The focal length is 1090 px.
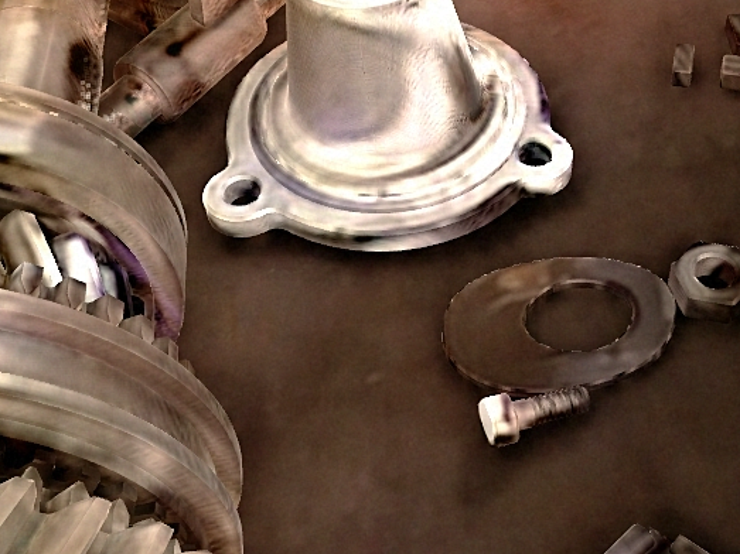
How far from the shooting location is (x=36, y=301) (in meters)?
0.146

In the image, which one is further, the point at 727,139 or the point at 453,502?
the point at 727,139

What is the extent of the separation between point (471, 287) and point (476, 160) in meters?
0.031

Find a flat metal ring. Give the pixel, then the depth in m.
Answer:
(481, 324), 0.236 m

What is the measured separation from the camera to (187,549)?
0.159 meters

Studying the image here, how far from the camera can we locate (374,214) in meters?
0.247

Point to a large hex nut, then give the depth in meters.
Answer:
(701,263), 0.238 meters

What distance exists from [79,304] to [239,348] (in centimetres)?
8.5

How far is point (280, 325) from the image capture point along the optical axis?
24.5 centimetres

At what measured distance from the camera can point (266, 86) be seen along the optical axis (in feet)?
0.900

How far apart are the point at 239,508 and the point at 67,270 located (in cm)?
6.3

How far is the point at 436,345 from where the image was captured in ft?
0.779

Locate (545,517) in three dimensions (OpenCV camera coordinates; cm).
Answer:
(3.4, 4.7, 20.9)

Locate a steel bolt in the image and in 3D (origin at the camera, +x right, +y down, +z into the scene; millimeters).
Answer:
(507, 417), at (27, 28, 213)

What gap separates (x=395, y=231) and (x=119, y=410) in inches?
4.32

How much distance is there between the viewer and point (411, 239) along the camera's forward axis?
0.804 ft

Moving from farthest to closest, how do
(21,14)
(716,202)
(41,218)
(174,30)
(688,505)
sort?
(174,30)
(716,202)
(21,14)
(688,505)
(41,218)

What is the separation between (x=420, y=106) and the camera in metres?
0.238

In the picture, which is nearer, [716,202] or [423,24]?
[423,24]

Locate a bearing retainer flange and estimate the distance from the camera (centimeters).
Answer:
(415, 168), 24.8 centimeters

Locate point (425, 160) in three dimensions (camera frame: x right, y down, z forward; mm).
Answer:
(13, -27, 249)

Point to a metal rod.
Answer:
(186, 24)
